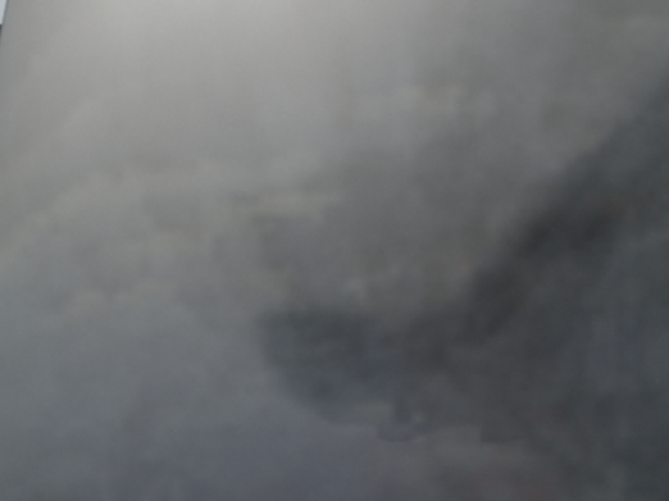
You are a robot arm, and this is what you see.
Operator: How far into the scene is the point at (x=579, y=187), counting from the camera (inches)?
Robot: 4.9
Operator: What distance separates the point at (x=230, y=3) from the camera (inches)?
Robot: 4.4
Operator: Estimate the distance between the camera and the point at (x=354, y=109). Use inches.
Robot: 4.7
Operator: Which of the two, the point at (x=618, y=292) or the point at (x=472, y=110), is further from the camera?
Robot: point at (x=618, y=292)
Operator: What's the spatial distance between the point at (x=618, y=292) and the point at (x=579, y=187) (inches)?
Robot: 1.1
Operator: what depth is the point at (x=73, y=98) at
Use inches.
Robot: 4.9
Operator: Check: the point at (x=501, y=72) nearer than 3 inches to camera?
Robot: no
